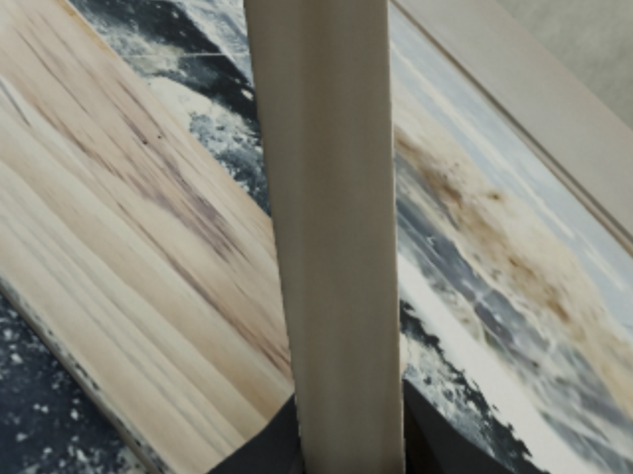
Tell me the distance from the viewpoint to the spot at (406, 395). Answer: The camera is 9.3 cm from the spot at (406, 395).
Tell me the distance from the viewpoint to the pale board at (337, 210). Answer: The camera is 6.0 cm from the pale board at (337, 210).
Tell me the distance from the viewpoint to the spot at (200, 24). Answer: The camera is 55.2 cm from the spot at (200, 24).
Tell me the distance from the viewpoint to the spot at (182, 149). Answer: The camera is 38.5 cm from the spot at (182, 149).
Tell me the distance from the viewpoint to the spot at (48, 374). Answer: The camera is 25.1 cm from the spot at (48, 374).
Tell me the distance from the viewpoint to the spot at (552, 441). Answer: The camera is 39.2 cm from the spot at (552, 441).
